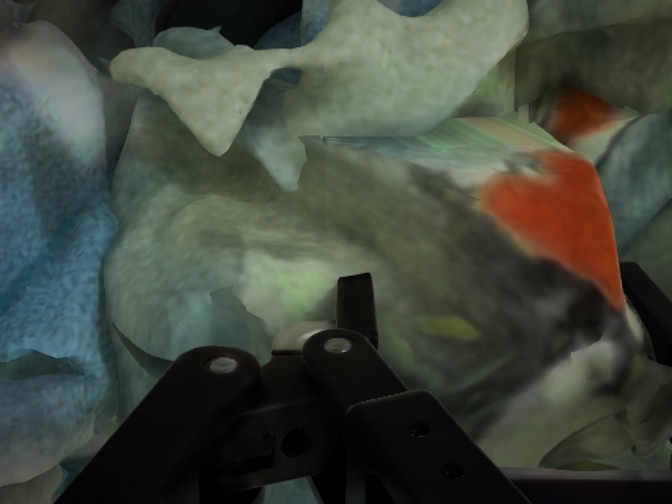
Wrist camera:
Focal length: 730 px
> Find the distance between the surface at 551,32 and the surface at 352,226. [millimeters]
I'd say 62 mm.
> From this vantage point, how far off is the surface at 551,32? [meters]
Approximately 0.162 m.
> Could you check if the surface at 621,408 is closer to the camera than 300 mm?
yes
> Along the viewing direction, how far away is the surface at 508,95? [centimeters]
It's 18.0 cm away.
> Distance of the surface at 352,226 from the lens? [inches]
About 6.4 in from the camera.
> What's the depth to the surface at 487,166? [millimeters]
Around 145 mm.
